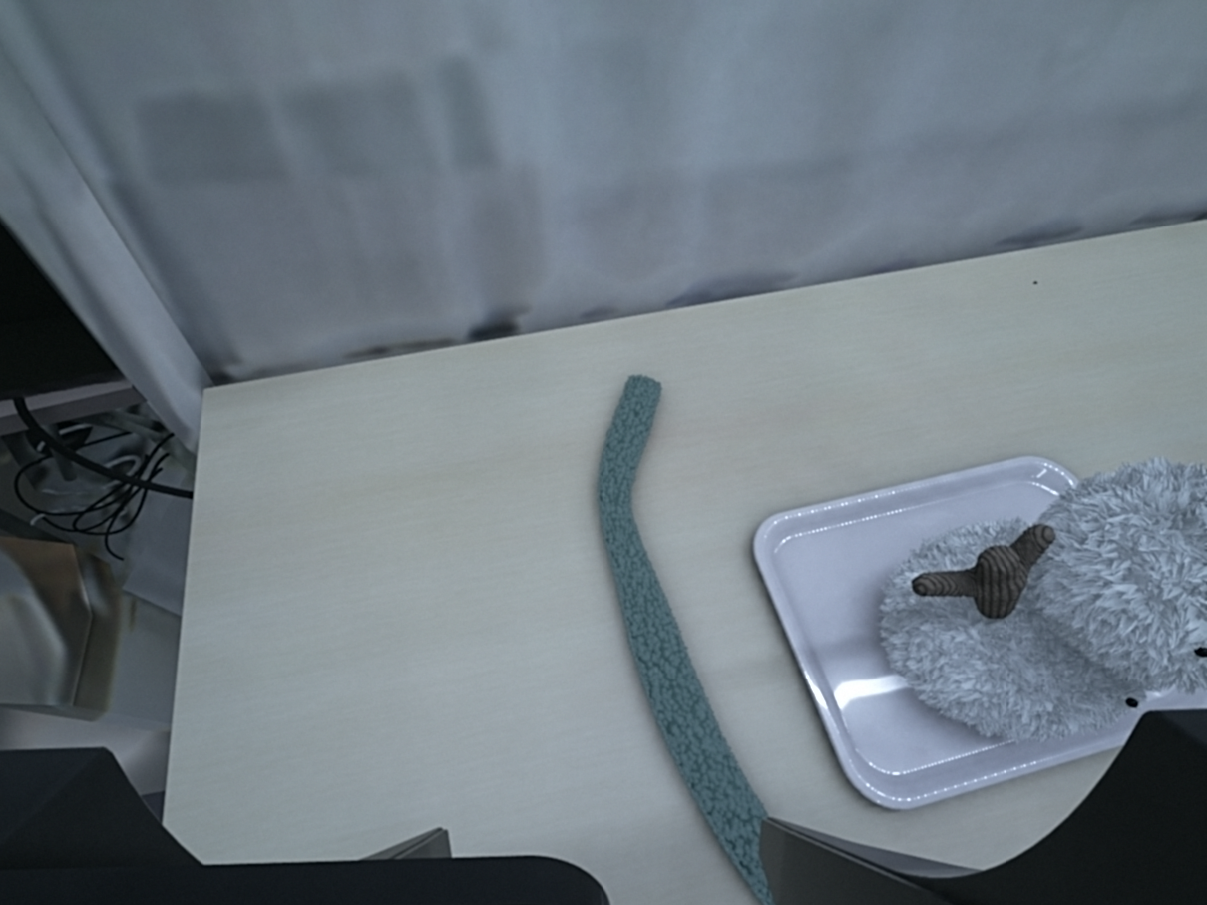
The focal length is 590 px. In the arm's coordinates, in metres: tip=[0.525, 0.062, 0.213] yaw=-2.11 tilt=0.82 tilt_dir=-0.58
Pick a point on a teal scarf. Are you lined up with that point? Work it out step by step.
Teal scarf: pixel (683, 714)
Where the gripper would land if lowered vertically: (581, 813)
Offset right in the picture: about 0.065 m
Offset up in the picture: about 0.052 m
Picture right, in the arm's axes = (cos(yaw), sin(yaw)) = (cos(-2.11), sin(-2.11)) = (-0.513, -0.858)
Picture up, in the arm's axes = (-sin(yaw), cos(yaw)) = (0.858, -0.513)
Move = offset right * picture right + offset up * picture up = 0.065 * (-0.513, -0.858) + 0.052 * (0.858, -0.513) = (0.011, -0.082) m
Goal = tip + move = (0.525, 0.062) + (0.011, -0.082) = (0.536, -0.020) m
Distance to move = sqrt(0.011^2 + (-0.082)^2) = 0.083 m
Lined up (within 0.02 m)? 0.083 >= 0.02, so no
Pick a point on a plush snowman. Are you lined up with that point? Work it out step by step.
Plush snowman: pixel (1060, 589)
Where the gripper would land if lowered vertically: (581, 813)
Offset right in the picture: about 0.235 m
Offset up in the picture: about 0.090 m
Picture right, in the arm's axes = (cos(yaw), sin(yaw)) = (cos(-2.11), sin(-2.11)) = (-0.513, -0.858)
Picture up, in the arm's axes = (-sin(yaw), cos(yaw)) = (0.858, -0.513)
Move = offset right * picture right + offset up * picture up = 0.235 * (-0.513, -0.858) + 0.090 * (0.858, -0.513) = (-0.043, -0.248) m
Goal = tip + move = (0.525, 0.062) + (-0.043, -0.248) = (0.482, -0.186) m
Distance to move = sqrt((-0.043)^2 + (-0.248)^2) = 0.252 m
Lined up (within 0.02 m)? 0.252 >= 0.02, so no
